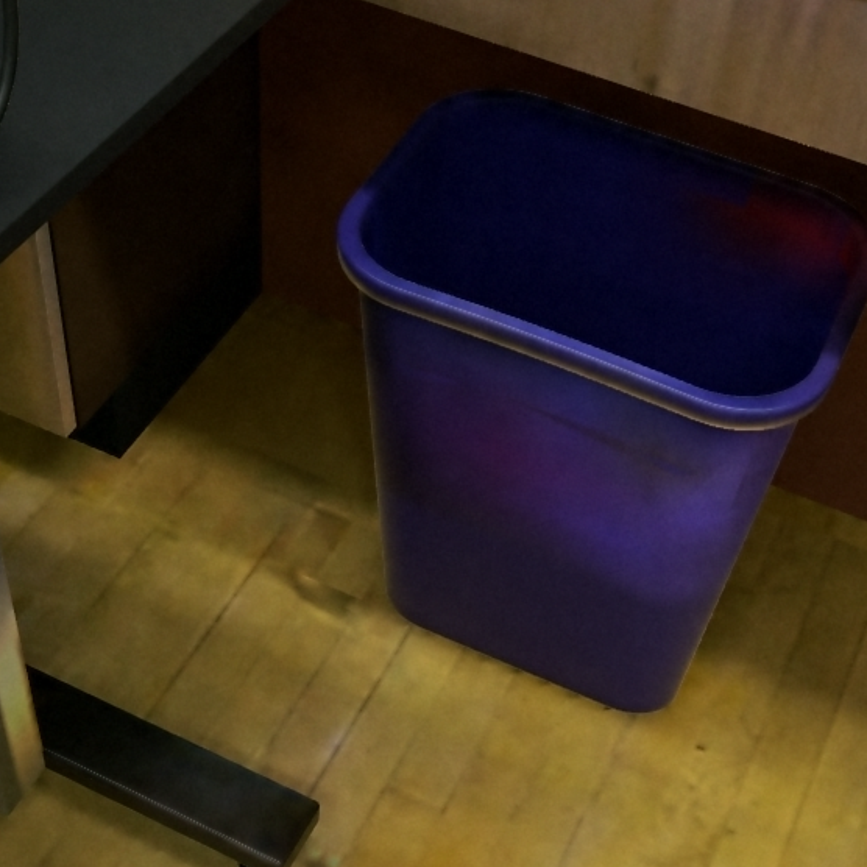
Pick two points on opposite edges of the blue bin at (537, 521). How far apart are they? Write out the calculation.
Real size ≈ 33.9 cm
Edges: (360, 298), (774, 473)
Apparent size = √((774 − 360)² + (473 − 298)²) = 449 px
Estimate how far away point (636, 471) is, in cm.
120.9
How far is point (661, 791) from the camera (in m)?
1.475
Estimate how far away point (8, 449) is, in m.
1.695
